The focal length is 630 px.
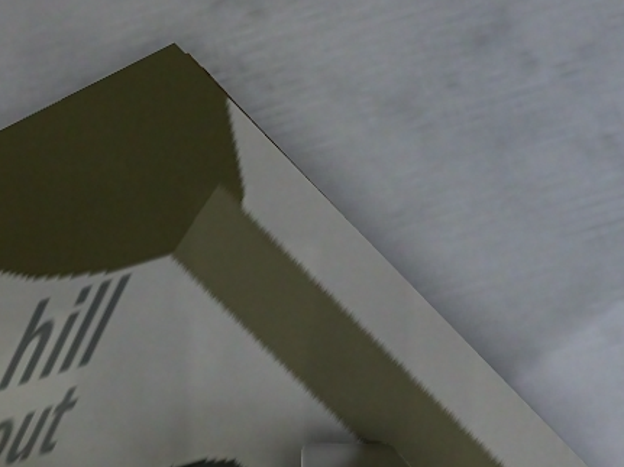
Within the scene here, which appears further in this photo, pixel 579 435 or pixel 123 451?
pixel 579 435

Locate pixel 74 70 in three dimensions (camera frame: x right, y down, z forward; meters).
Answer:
(-0.067, -0.046, 0.177)

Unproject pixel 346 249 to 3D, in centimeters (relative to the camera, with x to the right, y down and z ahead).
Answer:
(0.8, 0.4, 14.1)

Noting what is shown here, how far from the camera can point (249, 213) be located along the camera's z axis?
14.3 centimetres

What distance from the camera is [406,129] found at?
0.572ft

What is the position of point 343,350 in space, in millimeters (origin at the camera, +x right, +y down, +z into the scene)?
(7, 26, 138)

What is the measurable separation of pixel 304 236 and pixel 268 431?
0.044 metres

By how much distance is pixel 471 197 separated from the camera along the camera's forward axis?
0.172 m

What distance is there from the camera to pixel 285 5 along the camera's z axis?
0.180 m

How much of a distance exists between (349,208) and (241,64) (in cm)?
5.1

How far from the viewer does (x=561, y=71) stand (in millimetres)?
177

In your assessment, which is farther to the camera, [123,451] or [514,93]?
[514,93]

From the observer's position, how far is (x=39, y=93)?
0.576 ft

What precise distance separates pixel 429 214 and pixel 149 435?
9.1 cm

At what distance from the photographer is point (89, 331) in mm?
138

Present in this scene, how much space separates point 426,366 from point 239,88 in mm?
91

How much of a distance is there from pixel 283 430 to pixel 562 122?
0.364 feet

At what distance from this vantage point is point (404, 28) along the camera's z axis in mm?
179

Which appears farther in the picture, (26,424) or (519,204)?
(519,204)

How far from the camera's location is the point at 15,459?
133 millimetres

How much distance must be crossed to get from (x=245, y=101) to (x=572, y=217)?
0.306 feet
